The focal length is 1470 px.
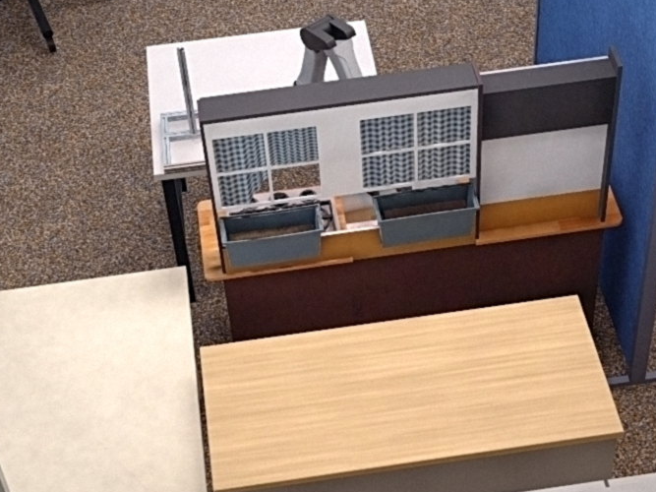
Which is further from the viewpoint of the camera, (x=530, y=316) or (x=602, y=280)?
(x=602, y=280)

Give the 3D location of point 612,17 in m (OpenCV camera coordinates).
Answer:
(0.735, -0.591, 3.815)

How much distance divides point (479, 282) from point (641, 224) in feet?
1.504

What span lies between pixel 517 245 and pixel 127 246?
4.455 feet

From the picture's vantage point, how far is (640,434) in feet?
13.217

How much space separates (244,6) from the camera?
545.0 cm

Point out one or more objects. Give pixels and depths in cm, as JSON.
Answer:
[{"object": "trough", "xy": [415, 232], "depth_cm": 373.8}, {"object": "blue-grey bin", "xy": [238, 222], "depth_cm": 373.1}]

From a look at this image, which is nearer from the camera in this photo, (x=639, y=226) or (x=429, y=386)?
(x=429, y=386)

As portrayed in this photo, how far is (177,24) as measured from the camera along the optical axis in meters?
5.399

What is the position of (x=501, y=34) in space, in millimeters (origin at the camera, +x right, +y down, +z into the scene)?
(616, -751, 5252)

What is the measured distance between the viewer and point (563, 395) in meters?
3.394

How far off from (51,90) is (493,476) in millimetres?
2488

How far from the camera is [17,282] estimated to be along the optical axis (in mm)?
4548

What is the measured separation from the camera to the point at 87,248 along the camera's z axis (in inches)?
182.42

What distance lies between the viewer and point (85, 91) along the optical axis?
16.946 feet

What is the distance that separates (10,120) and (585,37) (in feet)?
6.747

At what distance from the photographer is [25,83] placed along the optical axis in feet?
17.104

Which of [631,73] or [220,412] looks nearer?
[220,412]
